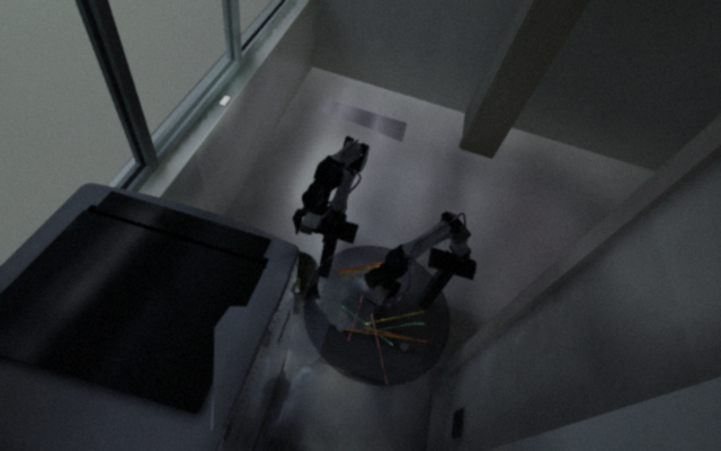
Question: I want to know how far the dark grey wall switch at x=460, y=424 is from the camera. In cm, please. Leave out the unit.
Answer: 140.9

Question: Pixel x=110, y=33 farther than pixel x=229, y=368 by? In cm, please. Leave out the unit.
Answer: 30.4

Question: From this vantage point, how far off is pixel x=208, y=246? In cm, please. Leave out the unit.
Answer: 102.6

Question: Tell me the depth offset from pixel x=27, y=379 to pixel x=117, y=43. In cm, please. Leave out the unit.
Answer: 40.9

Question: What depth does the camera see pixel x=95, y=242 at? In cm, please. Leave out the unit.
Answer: 93.4

